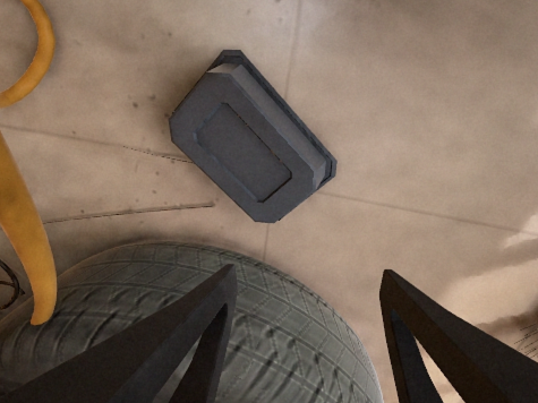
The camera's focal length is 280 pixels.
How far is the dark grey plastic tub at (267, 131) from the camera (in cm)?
28.0
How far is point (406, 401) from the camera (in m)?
0.085
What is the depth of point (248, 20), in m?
0.295
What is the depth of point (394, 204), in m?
0.362
